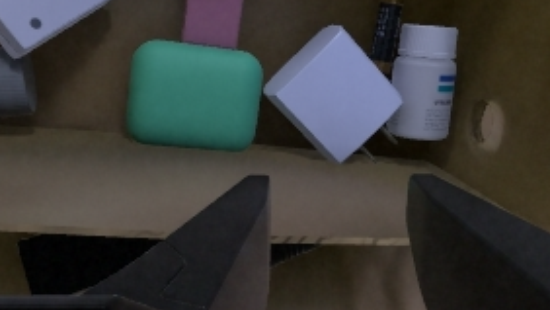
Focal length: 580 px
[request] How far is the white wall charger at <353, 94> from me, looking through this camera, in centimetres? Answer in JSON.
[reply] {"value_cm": 23.7}
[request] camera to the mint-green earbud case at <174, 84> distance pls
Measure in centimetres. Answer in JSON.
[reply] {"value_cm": 22.9}
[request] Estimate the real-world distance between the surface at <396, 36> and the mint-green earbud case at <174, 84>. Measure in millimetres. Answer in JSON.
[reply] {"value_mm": 100}
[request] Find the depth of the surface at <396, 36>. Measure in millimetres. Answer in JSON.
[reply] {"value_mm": 254}
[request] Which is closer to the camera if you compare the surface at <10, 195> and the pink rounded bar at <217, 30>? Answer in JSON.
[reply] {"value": "surface at <10, 195>"}
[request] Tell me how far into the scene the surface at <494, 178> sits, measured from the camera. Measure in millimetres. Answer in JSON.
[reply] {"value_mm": 222}
